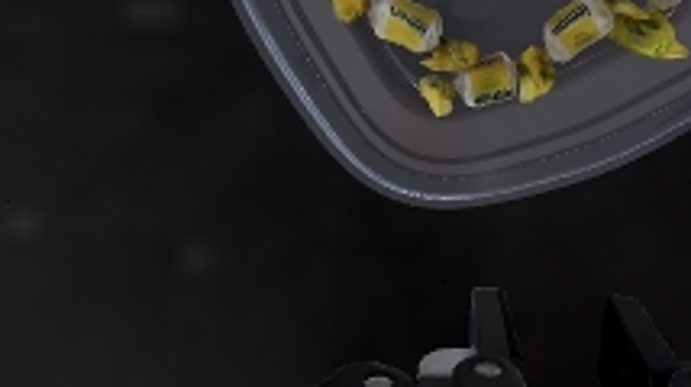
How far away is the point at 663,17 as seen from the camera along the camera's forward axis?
23.7 centimetres

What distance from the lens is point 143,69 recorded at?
0.276 meters

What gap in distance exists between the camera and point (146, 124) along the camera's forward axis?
0.923ft

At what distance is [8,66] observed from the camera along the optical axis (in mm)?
282

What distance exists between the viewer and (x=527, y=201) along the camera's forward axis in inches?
10.66

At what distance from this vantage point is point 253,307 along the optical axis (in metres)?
0.295
